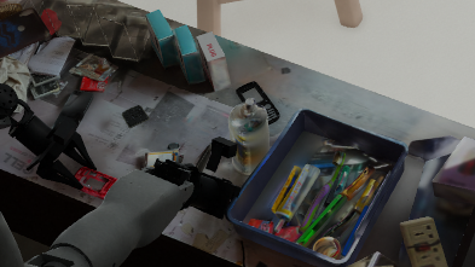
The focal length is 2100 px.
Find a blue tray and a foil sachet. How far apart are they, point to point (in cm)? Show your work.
Blue tray: at (295, 144), depth ≈ 395.5 cm
Foil sachet: at (97, 71), depth ≈ 411.2 cm
Gap across the image ≈ 41.8 cm
Depth gap = 411.2 - 395.5 = 15.7 cm
Total distance = sqrt(gap across the image^2 + depth gap^2) = sqrt(41.8^2 + 15.7^2) = 44.7 cm
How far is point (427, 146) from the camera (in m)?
3.917
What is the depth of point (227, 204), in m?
3.771
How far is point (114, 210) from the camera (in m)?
3.513
